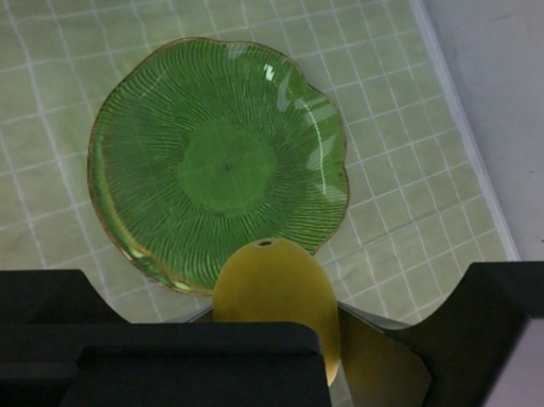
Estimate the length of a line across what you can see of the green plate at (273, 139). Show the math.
True size ≈ 23.7 cm
Edges: (93, 208), (339, 110)
Size in the image = sqrt((339 - 93)^2 + (208 - 110)^2) = 265 px
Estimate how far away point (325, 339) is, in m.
0.114
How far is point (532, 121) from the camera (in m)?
0.283
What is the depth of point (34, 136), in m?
0.253
